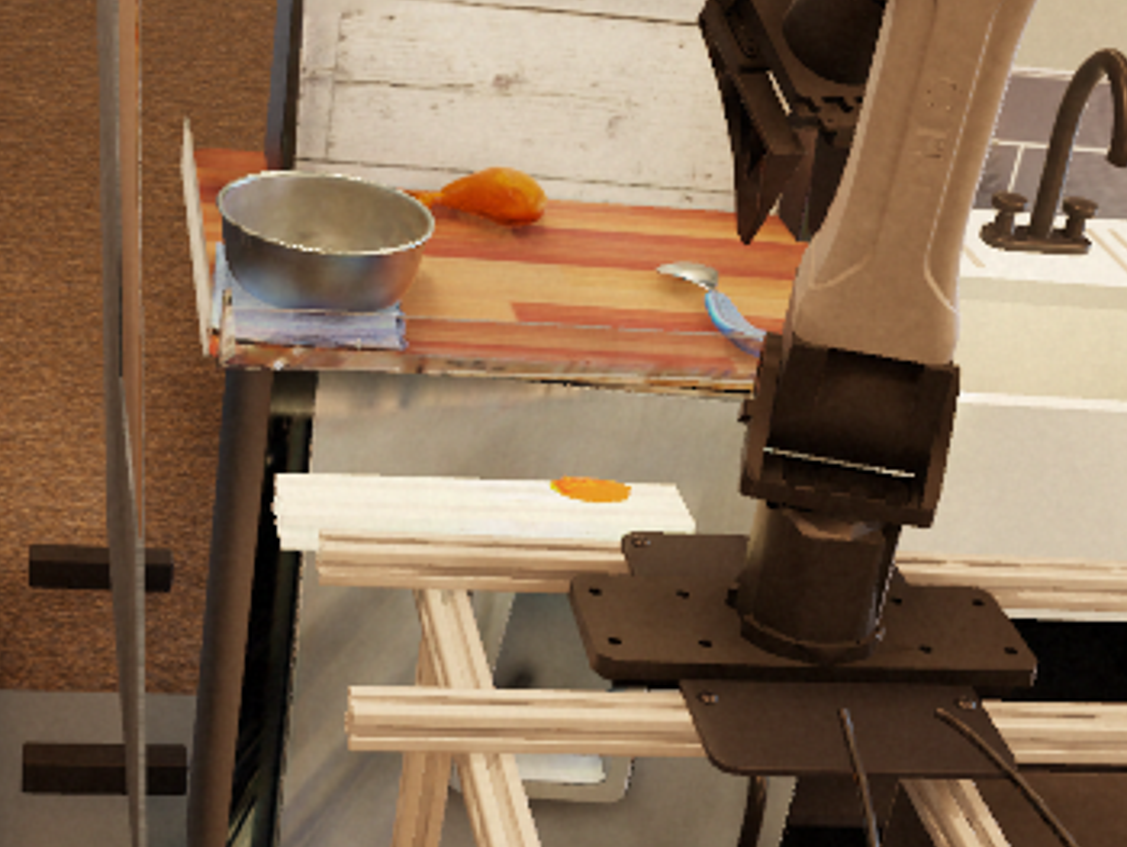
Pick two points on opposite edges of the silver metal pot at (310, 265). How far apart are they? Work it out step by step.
Actual size ≈ 10.8 cm
Opposite edges: (222, 241), (427, 241)
Apparent size = 427 - 222 = 205 px
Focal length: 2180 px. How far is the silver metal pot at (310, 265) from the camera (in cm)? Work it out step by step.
Depth = focal length × actual size / apparent size = 2180 × 10.8 / 205 = 114.8 cm
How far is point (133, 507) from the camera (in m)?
1.350
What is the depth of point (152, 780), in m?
1.647
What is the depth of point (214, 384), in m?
2.275
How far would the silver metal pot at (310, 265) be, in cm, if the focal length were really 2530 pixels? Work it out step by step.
Depth = focal length × actual size / apparent size = 2530 × 10.8 / 205 = 133.3 cm
